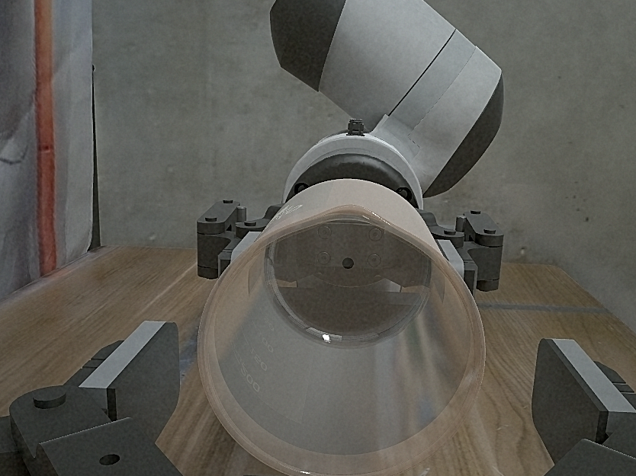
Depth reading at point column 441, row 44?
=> 16.2 inches
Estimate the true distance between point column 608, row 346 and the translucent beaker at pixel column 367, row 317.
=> 19.4 inches
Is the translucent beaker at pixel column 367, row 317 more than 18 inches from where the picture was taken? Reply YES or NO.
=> NO
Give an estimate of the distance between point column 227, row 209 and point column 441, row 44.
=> 8.2 inches
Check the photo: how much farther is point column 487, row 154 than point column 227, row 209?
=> 25.7 inches
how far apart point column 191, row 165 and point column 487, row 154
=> 18.5 inches
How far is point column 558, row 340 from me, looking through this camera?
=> 5.3 inches
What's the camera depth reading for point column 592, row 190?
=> 37.0 inches
